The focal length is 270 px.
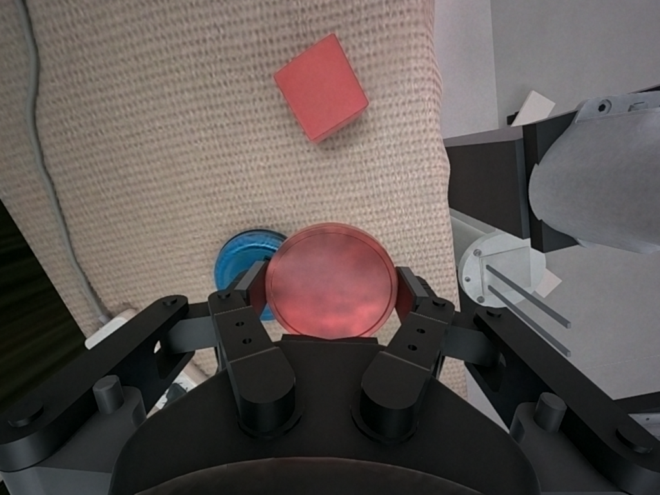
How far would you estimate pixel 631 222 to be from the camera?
0.819 ft

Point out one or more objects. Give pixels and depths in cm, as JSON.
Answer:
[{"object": "grey power strip cable", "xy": [30, 91], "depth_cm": 33.4}, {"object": "red cube block", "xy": [330, 86], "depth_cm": 26.9}]

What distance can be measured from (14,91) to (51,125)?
5.2cm

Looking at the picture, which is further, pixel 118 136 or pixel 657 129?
pixel 118 136

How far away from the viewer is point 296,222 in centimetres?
38.7

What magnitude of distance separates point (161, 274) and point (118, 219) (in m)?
0.10

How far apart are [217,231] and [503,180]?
425 mm

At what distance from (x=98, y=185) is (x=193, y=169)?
0.453 feet

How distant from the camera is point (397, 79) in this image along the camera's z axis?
0.33m

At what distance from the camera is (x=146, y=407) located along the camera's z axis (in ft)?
0.27

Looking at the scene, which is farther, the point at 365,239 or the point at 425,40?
the point at 425,40

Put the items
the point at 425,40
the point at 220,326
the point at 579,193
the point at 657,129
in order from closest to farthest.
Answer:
1. the point at 220,326
2. the point at 657,129
3. the point at 579,193
4. the point at 425,40

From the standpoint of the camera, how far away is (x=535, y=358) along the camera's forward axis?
78 mm

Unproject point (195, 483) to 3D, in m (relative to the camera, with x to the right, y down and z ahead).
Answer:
(-0.013, 0.023, 0.026)

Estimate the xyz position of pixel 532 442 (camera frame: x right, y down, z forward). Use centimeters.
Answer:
(4.7, 4.5, 6.2)

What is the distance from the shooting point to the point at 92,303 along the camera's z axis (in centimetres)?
42.1

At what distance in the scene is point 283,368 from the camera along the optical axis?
0.201 ft

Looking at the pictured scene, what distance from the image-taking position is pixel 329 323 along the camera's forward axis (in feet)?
0.49
